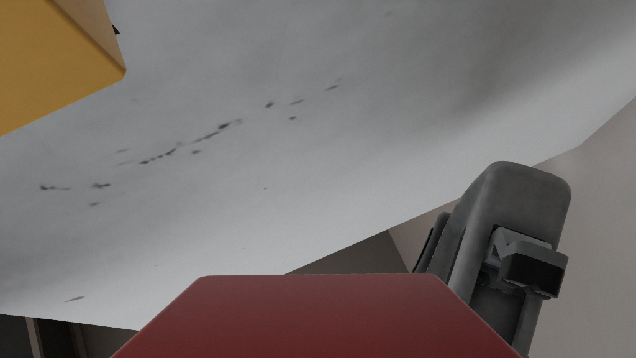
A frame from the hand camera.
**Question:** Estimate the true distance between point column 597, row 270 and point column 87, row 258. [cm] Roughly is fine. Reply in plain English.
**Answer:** I'd say 88 cm.

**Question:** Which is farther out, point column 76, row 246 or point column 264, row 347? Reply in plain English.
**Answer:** Point column 76, row 246 is the farther one.

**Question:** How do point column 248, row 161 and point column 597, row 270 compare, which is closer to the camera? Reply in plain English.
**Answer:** Pretty sure it's point column 248, row 161.

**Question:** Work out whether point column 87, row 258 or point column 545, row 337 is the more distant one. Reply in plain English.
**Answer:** Looks like point column 545, row 337.

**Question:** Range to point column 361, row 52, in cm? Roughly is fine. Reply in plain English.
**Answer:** Maybe 27 cm.

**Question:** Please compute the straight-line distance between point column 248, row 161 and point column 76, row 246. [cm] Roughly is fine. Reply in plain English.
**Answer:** The distance is about 14 cm.

